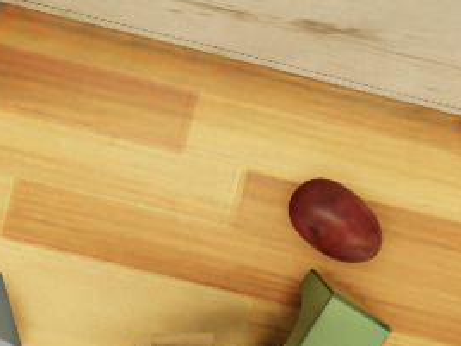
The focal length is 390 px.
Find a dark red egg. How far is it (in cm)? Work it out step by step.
Pixel: (338, 231)
Edges: (300, 186), (373, 259)
Apparent size = √((373 - 300)² + (259 - 186)²) = 103 px
Actual size ≈ 4.6 cm
Depth = focal length × actual size / apparent size = 390 × 4.6 / 103 = 17.4 cm
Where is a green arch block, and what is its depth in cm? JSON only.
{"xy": [332, 334], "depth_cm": 16.2}
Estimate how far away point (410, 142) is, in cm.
18.4
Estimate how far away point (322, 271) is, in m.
0.19
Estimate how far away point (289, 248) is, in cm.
18.8
